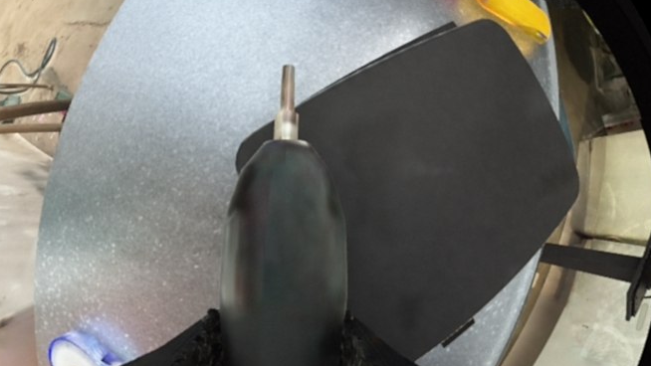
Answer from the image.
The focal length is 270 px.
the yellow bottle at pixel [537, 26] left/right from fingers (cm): right by 28.9
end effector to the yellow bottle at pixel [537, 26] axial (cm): 16.6
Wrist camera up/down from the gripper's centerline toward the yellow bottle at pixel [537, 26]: up
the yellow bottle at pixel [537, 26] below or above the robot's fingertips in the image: above
